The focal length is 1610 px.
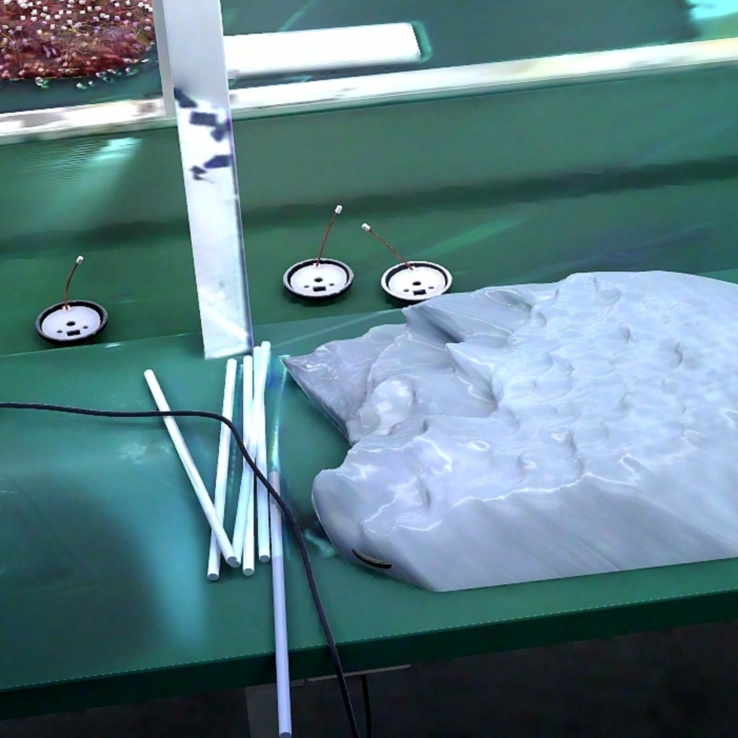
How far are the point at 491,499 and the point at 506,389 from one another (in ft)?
0.419

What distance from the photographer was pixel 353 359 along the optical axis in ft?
4.506

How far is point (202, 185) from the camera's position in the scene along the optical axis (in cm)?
132.6

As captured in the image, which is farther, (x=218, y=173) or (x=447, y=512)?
(x=218, y=173)

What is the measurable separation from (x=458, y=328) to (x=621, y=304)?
14.2 centimetres

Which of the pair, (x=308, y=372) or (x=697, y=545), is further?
(x=308, y=372)

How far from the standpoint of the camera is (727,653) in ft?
6.957

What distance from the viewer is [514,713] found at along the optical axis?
2.051 meters

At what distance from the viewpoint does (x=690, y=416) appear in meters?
1.246

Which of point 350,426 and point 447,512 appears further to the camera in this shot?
point 350,426

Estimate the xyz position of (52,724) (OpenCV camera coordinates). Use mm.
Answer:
(-406, 456, 2063)

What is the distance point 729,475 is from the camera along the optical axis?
4.022ft

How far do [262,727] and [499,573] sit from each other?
0.622 m

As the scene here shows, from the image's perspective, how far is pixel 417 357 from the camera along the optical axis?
1344 millimetres

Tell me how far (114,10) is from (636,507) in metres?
1.065

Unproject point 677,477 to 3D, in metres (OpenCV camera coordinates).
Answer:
(0.231, 0.081, 1.212)

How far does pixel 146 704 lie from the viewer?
208.4 centimetres
